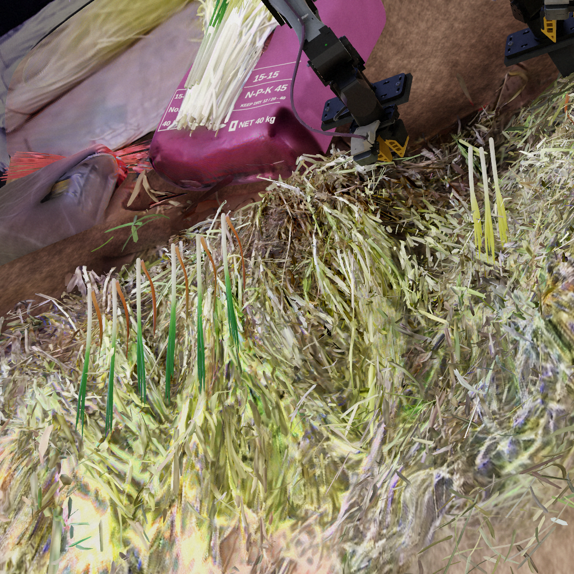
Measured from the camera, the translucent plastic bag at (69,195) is 4.79 meters away.
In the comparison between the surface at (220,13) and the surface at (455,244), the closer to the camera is the surface at (455,244).
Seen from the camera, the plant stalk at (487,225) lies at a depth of 3.83 meters.
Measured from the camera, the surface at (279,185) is 4.30 meters away.
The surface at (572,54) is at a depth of 4.15 meters.
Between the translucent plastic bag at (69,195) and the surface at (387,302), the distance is 1.17 meters.
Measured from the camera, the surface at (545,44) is 4.12 meters away.
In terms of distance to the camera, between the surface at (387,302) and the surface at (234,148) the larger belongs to the surface at (234,148).
